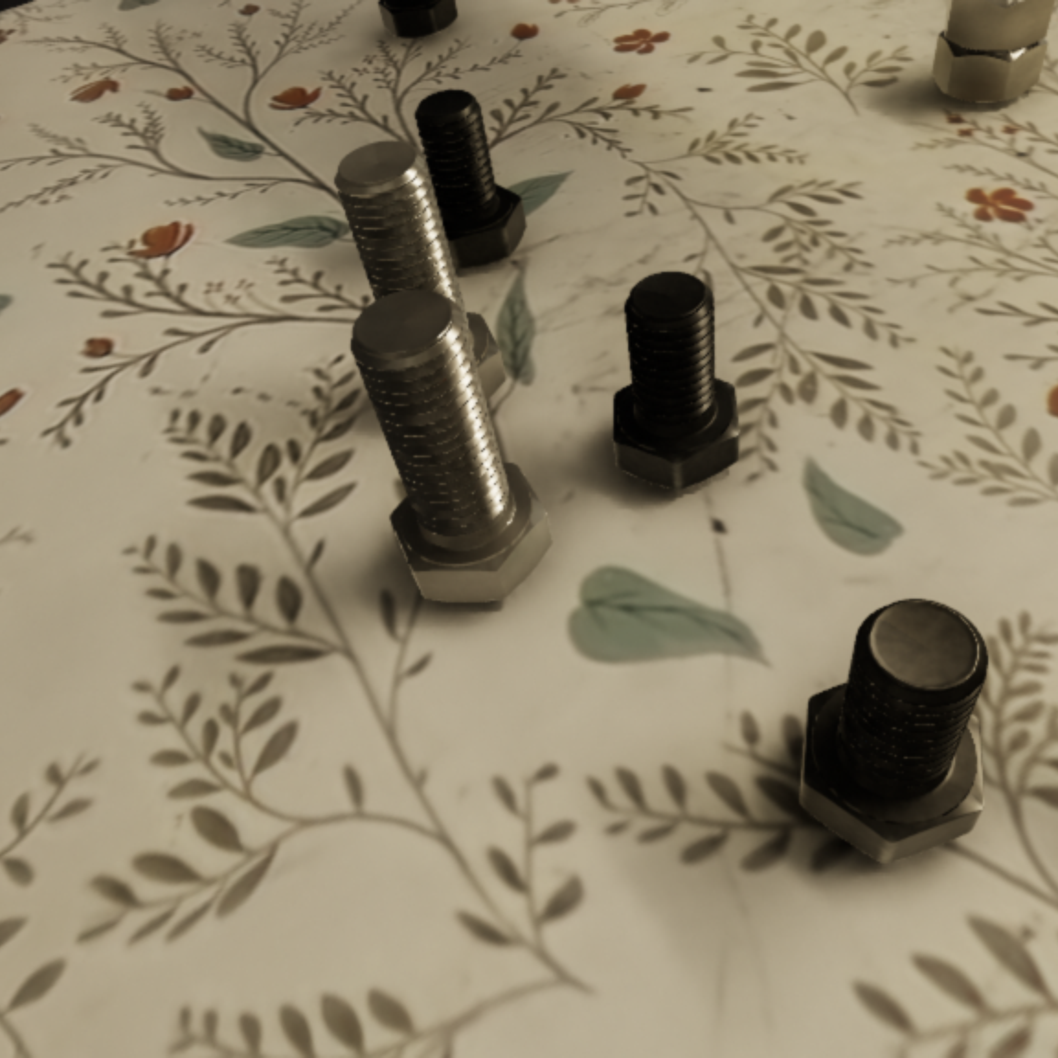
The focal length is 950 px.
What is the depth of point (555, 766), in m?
0.137
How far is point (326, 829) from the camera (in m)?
0.135
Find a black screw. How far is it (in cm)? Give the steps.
Position in the image: (684, 434)
Opposite edges: (676, 271), (676, 490)
Apparent size = 490 - 271 = 219 px
Real size ≈ 3.7 cm
Distance from the camera = focal length * real size / apparent size = 950 * 3.7 / 219 = 16.1 cm
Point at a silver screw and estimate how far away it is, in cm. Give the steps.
Position in the image: (460, 480)
Opposite edges: (377, 299), (502, 598)
Apparent size = sqrt((502 - 377)^2 + (598 - 299)^2) = 324 px
Real size ≈ 5.1 cm
Distance from the camera = focal length * real size / apparent size = 950 * 5.1 / 324 = 15.0 cm
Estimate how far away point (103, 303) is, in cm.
22.8
